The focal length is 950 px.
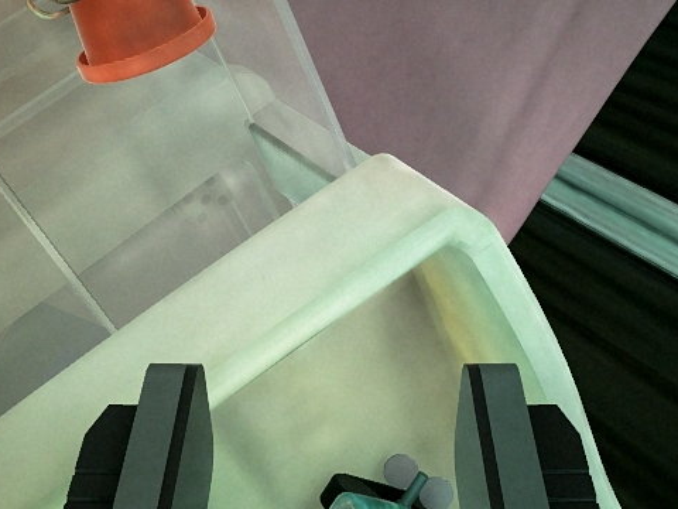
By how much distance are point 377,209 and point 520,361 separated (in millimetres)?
45

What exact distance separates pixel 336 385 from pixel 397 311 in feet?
0.070

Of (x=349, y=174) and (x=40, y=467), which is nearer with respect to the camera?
(x=40, y=467)

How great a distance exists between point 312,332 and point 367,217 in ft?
0.087

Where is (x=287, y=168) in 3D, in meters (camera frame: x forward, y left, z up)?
(0.236, 0.013, 0.021)

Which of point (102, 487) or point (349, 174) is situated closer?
point (102, 487)

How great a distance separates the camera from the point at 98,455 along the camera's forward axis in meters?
0.117

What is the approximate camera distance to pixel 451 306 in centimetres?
21.0

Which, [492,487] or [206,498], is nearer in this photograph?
[492,487]

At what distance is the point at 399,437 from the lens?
233mm

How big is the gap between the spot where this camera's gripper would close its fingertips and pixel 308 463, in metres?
0.093

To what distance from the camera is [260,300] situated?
176mm

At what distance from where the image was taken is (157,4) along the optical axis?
18.6 cm

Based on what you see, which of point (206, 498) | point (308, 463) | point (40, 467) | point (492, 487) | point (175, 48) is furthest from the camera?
point (308, 463)

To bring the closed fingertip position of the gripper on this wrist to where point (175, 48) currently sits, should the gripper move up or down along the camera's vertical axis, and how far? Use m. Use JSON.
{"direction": "up", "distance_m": 0.066}

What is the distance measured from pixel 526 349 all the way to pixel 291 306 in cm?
5.2

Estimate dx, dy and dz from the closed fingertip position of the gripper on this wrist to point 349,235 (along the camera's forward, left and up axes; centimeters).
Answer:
(5.4, -0.3, 2.9)

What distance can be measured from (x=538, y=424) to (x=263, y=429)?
95 millimetres

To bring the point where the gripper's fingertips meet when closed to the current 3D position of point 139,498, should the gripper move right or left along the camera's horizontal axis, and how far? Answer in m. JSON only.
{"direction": "left", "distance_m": 0.022}

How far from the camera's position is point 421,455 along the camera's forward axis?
242 mm

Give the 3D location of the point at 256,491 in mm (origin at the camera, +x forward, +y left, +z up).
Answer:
(211, 18, -53)

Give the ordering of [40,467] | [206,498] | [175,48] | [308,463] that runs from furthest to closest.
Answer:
[308,463] > [175,48] > [40,467] > [206,498]

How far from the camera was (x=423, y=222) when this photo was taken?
18.0cm

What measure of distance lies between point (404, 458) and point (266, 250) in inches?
2.81

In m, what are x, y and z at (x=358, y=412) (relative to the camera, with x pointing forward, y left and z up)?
(0.220, -0.004, -0.036)

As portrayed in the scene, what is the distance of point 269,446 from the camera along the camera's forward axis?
0.207 metres

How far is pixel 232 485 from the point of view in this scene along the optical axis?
0.206 metres
